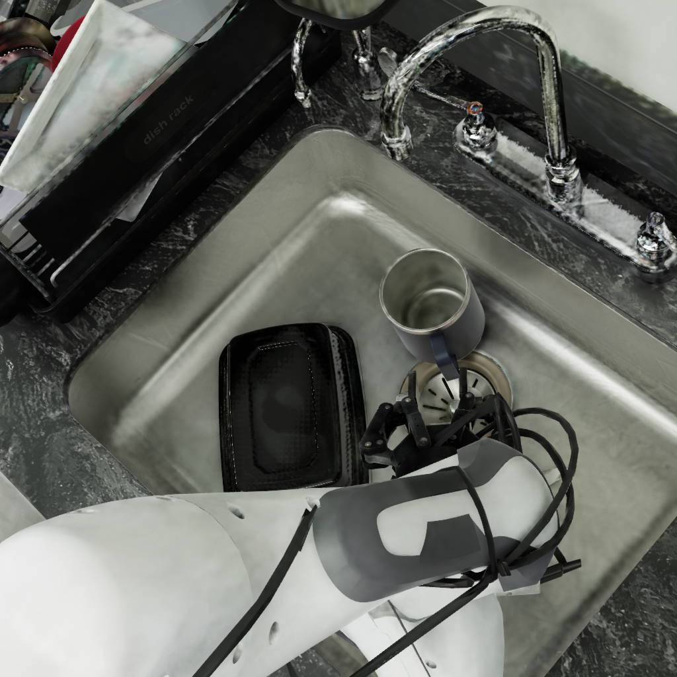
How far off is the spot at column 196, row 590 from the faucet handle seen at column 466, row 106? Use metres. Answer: approx 0.668 m
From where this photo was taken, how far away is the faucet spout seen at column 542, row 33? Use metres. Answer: It's about 0.862 m away.
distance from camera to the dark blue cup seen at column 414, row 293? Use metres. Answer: Roughly 1.221 m from the viewpoint.
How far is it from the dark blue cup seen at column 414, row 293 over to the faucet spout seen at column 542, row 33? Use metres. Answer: I get 0.407 m.
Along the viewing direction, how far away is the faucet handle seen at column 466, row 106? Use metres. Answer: It's 1.081 m away.
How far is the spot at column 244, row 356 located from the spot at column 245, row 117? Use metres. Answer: approx 0.242 m
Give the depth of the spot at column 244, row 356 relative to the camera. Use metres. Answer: 1.204 m or so.
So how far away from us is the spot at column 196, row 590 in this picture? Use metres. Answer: Maybe 0.529 m.
